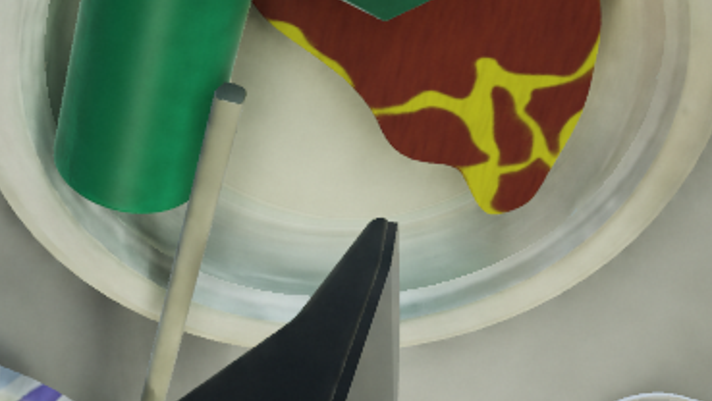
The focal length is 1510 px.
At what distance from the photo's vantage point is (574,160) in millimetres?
330

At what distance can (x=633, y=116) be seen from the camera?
12.54 inches

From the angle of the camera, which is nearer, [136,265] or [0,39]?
[0,39]

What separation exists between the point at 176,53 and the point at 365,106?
0.196 ft

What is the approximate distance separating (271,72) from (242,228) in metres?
0.04

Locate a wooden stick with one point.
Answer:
(219, 132)

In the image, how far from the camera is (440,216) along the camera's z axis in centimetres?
34.0

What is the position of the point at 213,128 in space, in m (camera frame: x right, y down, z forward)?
(-0.027, -0.014, 0.287)

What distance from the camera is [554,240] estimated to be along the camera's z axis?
33.4cm

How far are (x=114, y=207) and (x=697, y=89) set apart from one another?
0.392 ft

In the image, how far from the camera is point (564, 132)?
0.31 m

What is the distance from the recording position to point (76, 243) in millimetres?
316

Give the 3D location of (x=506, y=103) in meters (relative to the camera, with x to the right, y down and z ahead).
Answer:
(0.031, -0.020, 0.308)

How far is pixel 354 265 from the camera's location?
14.0 centimetres

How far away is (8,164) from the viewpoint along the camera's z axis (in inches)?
11.91

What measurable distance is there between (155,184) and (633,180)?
10.2cm

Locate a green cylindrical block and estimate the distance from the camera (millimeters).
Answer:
(139, 8), 265 millimeters
